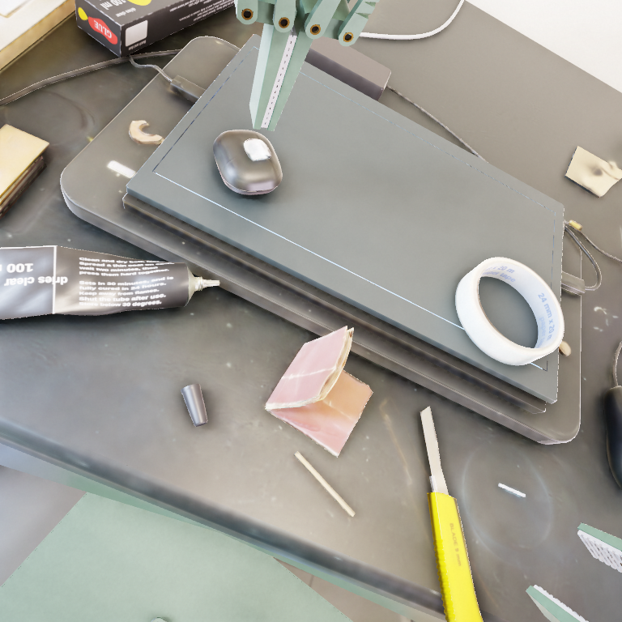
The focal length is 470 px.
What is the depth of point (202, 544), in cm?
67.9
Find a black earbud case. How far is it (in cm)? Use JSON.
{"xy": [249, 152], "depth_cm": 34.6}
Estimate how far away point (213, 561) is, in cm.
67.4
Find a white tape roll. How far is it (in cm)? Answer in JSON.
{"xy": [504, 354], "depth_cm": 35.8}
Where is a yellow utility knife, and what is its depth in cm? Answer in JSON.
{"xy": [451, 543], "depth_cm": 32.7}
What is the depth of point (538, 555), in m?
0.356
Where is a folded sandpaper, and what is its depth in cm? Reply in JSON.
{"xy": [300, 402], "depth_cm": 30.7}
